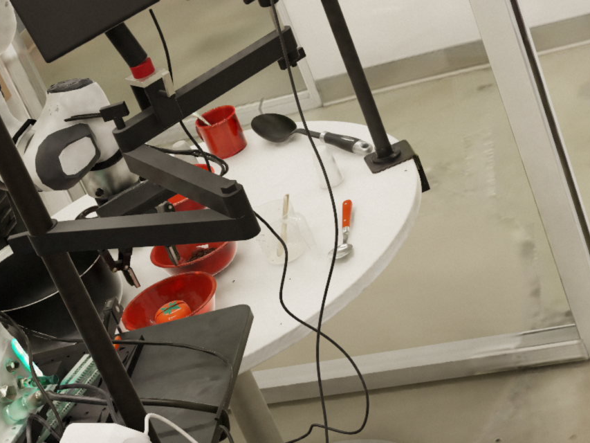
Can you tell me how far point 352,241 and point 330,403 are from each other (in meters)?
1.022

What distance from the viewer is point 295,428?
3.157 m

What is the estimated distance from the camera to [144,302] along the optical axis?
7.324 ft

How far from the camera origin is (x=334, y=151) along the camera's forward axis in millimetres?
2581

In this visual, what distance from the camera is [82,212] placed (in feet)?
8.112

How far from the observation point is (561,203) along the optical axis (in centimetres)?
279.6

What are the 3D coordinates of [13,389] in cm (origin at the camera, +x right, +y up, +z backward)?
(-35.6, -21.2, -172.7)

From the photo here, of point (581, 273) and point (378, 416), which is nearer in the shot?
point (581, 273)

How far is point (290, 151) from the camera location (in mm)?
2660

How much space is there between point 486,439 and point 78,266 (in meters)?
0.965

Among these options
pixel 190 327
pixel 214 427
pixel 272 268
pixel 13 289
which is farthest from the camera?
pixel 13 289

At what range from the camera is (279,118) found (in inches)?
108.21

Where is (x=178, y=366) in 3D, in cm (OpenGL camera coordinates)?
(-15.6, -19.4, -182.8)

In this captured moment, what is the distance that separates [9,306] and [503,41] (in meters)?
1.059

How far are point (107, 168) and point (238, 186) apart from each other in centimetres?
78.1

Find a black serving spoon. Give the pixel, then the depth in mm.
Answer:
[285,128], 2737 mm

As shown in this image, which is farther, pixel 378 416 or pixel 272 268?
pixel 378 416

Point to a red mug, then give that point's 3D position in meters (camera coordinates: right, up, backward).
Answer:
(225, 140), at (-0.139, 0.161, -2.722)

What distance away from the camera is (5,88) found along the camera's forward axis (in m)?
2.913
